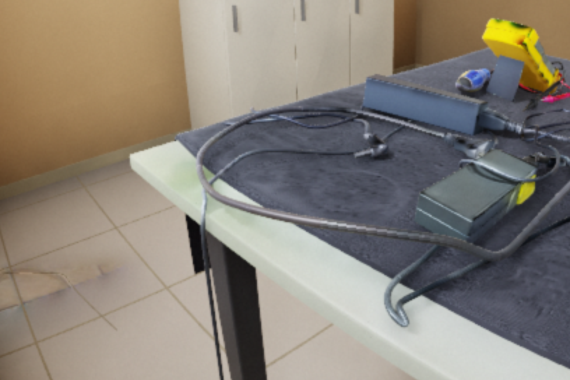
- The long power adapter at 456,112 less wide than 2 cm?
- No
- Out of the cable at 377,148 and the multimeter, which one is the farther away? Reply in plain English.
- The multimeter is further.
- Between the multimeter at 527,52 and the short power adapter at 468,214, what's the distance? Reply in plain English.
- Close to 33.9 cm.
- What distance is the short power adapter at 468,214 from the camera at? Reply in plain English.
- Estimated at 27.9 cm.
